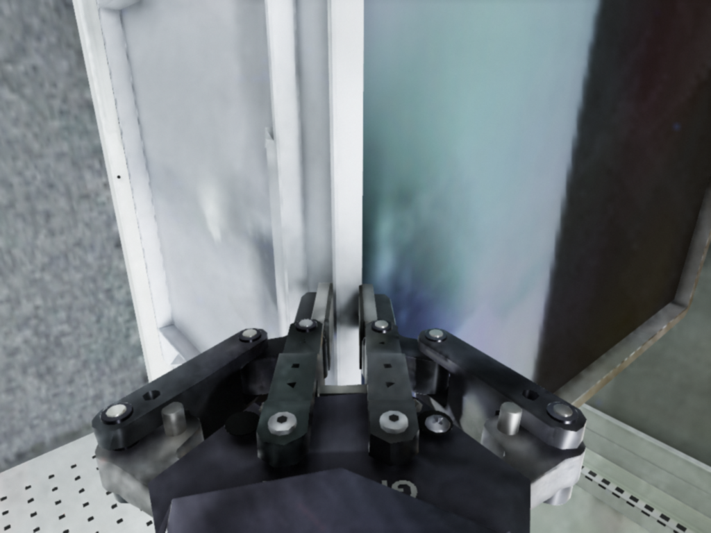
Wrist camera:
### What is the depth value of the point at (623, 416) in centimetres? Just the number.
88.1

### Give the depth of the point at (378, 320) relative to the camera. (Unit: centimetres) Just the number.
16.0

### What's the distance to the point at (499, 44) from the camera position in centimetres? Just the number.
23.2

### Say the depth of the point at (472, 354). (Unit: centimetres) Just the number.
14.3

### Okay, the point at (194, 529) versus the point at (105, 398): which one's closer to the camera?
point at (194, 529)

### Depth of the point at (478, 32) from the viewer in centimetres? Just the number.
21.9

